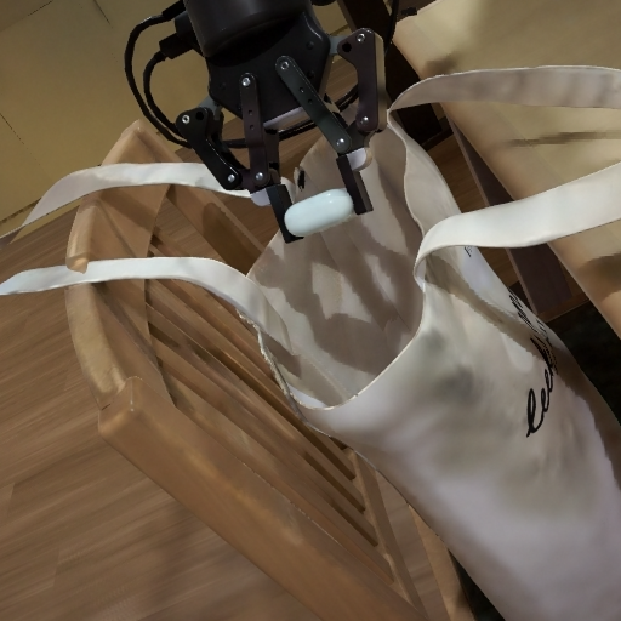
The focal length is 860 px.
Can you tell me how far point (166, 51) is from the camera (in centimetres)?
63.1

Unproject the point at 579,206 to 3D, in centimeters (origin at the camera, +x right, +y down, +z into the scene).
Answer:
(13.5, -5.2, 43.3)

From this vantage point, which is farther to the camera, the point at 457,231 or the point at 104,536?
the point at 104,536

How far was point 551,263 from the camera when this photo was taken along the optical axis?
3.650 feet

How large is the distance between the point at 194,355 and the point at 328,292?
12.5 centimetres

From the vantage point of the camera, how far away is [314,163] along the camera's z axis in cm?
72.7

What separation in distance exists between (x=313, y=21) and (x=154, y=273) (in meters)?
0.19

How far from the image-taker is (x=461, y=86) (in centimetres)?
60.7

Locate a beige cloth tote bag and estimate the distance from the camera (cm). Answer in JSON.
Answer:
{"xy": [414, 323], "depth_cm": 80.7}

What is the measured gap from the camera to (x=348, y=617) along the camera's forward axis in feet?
1.81

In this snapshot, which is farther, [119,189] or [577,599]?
[119,189]

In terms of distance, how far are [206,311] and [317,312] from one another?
0.360 ft

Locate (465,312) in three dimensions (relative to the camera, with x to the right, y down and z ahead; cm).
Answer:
(9.3, 0.1, 51.5)

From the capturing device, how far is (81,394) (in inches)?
91.79

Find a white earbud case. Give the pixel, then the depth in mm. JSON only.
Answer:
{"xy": [308, 216], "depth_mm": 520}

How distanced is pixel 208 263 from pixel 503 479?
0.24m

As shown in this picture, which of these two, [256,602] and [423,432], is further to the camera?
[256,602]

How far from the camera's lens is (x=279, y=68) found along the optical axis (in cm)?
52.1

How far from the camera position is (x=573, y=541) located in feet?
1.94
